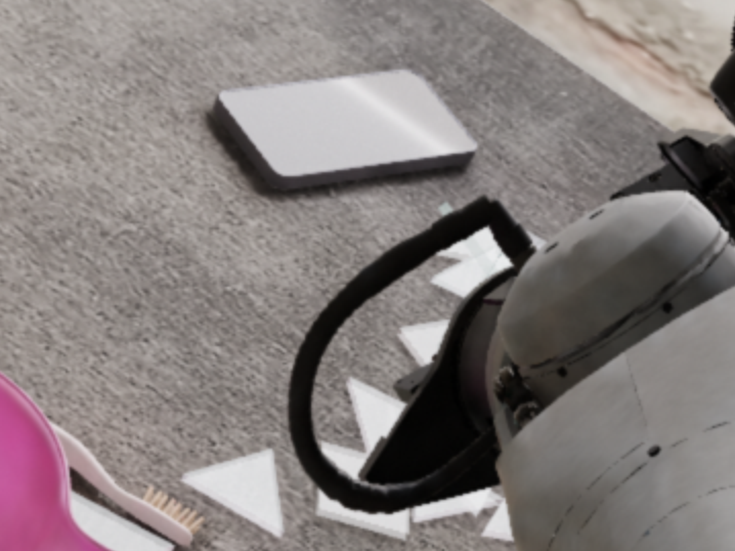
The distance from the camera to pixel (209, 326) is 1.51 meters.
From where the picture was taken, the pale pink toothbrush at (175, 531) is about 1.38 meters away.
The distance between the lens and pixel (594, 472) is 0.71 meters.
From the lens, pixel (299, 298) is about 1.56 meters away.
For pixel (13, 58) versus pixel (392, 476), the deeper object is pixel (13, 58).
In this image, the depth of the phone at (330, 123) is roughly 1.67 meters.
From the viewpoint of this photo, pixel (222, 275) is 1.55 meters away.
